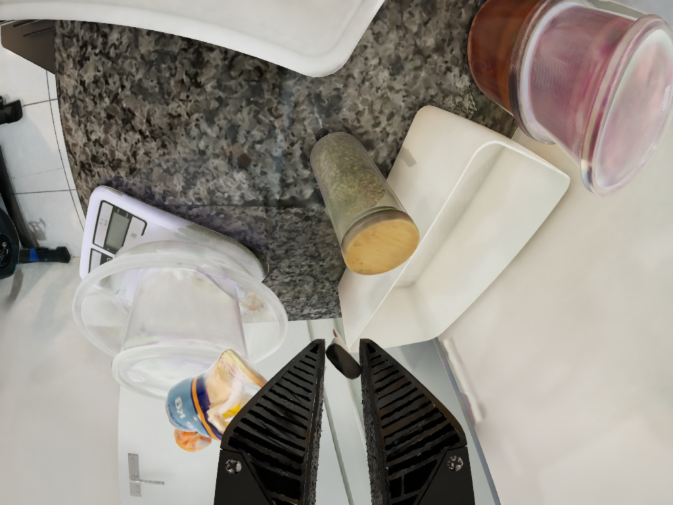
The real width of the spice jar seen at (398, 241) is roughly 5.1 cm.
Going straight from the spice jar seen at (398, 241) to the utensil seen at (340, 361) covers 11.0 cm.
